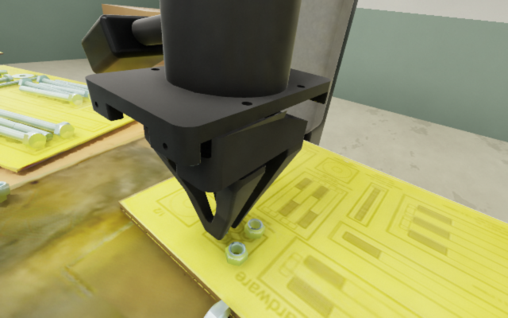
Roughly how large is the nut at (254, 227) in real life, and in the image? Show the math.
True size ≈ 1.4 cm
Endpoints: (254, 218), (254, 238)
Size in pixels = 238 − 218 = 20 px
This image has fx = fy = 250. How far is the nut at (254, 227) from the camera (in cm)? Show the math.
Distance = focal length × true size / size in pixels = 250 × 1.4 / 20 = 17.5 cm
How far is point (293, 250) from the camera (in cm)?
17.2
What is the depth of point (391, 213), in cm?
21.8
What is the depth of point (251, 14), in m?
0.082
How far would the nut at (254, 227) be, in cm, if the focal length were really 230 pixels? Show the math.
Distance = focal length × true size / size in pixels = 230 × 1.4 / 20 = 16.1 cm
